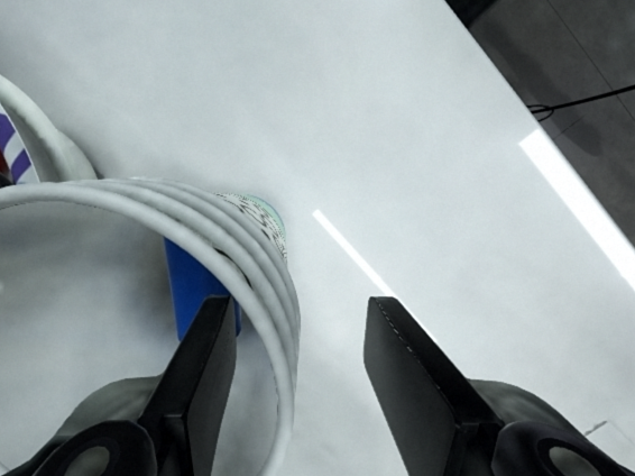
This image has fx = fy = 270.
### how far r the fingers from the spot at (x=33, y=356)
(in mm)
83 mm.

